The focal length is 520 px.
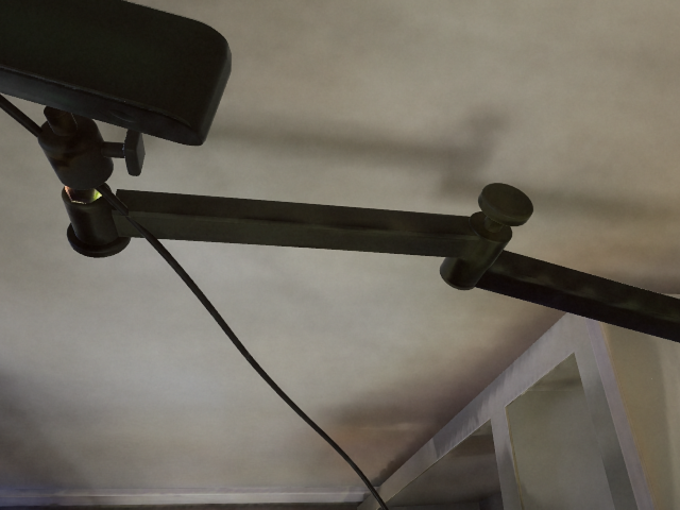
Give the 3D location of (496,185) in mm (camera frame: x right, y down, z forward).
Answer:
(84, -37, 282)

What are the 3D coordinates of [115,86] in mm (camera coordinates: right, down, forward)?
(-69, -51, 161)

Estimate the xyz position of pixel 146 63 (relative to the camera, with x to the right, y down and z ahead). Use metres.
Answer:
(-0.059, -0.059, 0.161)

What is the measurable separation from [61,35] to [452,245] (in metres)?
0.207

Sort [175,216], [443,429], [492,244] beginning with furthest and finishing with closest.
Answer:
[443,429] → [492,244] → [175,216]

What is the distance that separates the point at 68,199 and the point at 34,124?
0.042 meters

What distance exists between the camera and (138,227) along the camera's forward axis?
26.8cm

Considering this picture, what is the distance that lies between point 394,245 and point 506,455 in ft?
1.278

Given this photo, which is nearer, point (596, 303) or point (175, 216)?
point (175, 216)

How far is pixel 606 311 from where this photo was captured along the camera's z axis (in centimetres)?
32.4

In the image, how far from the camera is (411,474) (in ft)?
2.902

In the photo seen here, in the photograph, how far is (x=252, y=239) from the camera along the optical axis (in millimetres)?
281

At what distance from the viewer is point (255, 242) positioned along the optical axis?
0.931 feet

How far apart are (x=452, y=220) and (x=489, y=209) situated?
2.7 cm

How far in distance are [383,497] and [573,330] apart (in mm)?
715

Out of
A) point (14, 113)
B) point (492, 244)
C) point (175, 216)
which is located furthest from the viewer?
point (492, 244)

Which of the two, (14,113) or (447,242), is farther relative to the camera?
(447,242)

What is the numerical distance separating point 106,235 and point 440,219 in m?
0.179

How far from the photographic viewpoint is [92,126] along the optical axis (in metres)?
0.228

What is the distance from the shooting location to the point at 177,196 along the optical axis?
0.896 ft

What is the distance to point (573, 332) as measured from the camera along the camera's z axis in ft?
1.562

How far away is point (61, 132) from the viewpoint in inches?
8.72

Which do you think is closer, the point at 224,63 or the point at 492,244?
the point at 224,63
